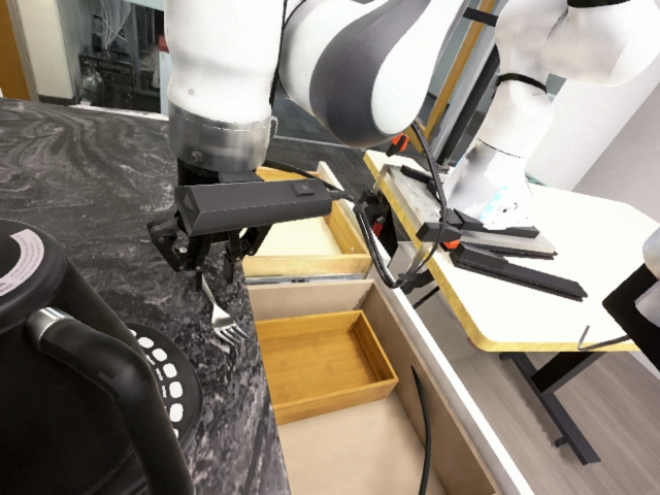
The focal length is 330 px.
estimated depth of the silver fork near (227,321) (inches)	16.0
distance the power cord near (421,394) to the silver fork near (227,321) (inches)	13.0
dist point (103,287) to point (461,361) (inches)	66.8
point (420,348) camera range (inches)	22.0
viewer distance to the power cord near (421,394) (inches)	20.7
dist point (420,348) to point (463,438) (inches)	5.6
